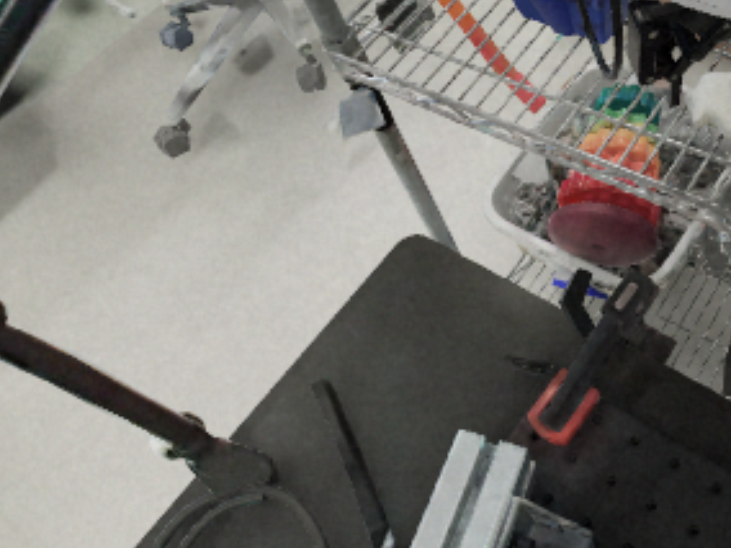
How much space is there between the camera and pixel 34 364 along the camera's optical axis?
42.6cm

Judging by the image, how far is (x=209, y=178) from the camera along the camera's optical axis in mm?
1771

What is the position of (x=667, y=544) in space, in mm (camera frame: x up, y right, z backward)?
(-142, 157, -388)

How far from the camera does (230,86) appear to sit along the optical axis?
6.264 ft

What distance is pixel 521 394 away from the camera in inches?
18.60

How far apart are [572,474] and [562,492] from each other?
1.1cm

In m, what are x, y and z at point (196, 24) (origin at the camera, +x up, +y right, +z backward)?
(0.617, -0.380, -2.073)

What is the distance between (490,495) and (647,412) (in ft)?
0.36

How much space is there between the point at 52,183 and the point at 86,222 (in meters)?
0.16

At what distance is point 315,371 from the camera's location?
0.54 metres

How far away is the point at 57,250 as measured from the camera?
5.911ft

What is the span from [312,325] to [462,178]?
1.279 ft

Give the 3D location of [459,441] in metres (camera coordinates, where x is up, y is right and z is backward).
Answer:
(-0.087, 0.052, -0.417)

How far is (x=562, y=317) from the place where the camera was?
487 millimetres

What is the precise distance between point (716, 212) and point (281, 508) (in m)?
0.34

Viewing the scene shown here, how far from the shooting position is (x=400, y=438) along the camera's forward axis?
49.0cm

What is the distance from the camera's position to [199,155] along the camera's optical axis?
71.59 inches
